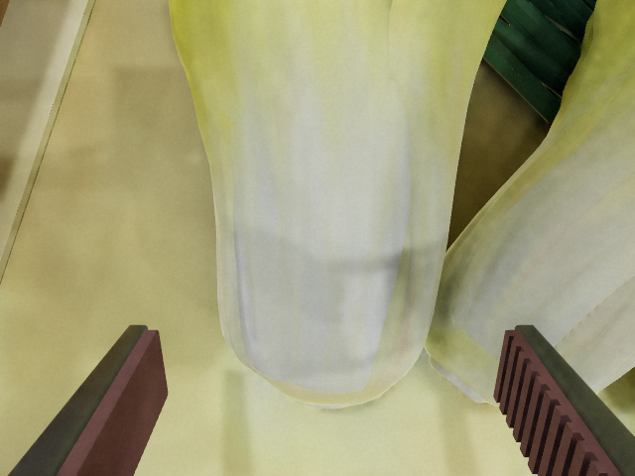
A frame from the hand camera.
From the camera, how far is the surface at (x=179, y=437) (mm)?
The camera is 185 mm from the surface at (x=179, y=437).
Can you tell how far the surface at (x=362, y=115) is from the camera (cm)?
Roughly 11 cm.
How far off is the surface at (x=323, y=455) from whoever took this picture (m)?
Somewhere near 0.20 m.
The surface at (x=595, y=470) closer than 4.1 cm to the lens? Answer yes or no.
No
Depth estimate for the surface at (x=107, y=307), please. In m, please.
About 0.18 m.
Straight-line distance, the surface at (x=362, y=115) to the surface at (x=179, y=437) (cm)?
Around 15 cm.
